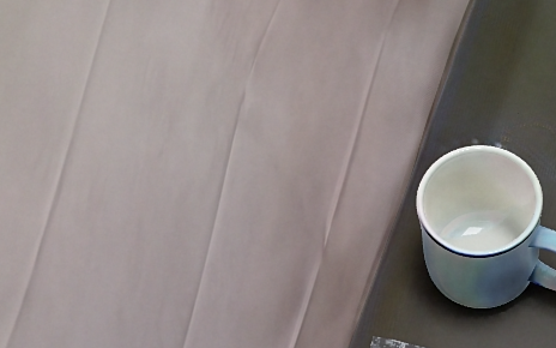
### distance the light blue mug at (x=464, y=241) and the spot at pixel (x=440, y=150)
(in inches) Just the number.
3.1

### Please report the distance between the lens and the spot at pixel (x=440, y=150). (in inches) Just the number.
45.0

### Say how far the spot at pixel (x=527, y=303) is from the spot at pixel (x=497, y=174). (in inches) Just the number.
3.8

### The light blue mug at (x=464, y=241) is how far from the camera? (in inches) Just the number.
43.2

### Please tell me the depth of the spot at pixel (x=425, y=175) as seen from the camera. (in inches) Just the number.
40.3

